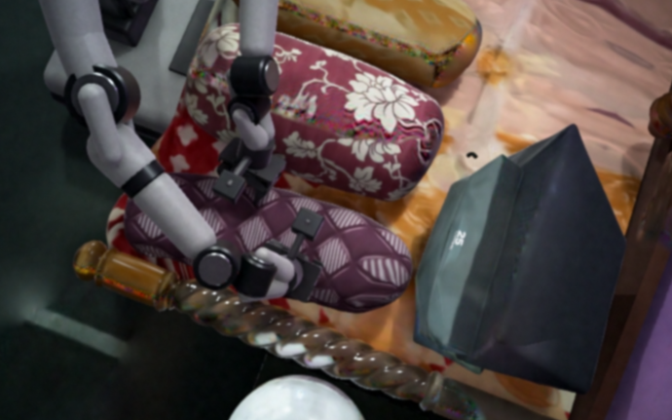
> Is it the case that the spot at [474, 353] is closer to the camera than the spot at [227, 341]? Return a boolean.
True
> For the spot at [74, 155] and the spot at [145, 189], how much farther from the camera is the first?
About 0.87 m.
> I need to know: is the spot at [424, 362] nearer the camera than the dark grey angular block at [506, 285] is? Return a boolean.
False
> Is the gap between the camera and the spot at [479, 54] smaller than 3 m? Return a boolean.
True
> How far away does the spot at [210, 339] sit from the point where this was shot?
About 1.76 m.
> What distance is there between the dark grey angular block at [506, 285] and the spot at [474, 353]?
About 0.11 m.
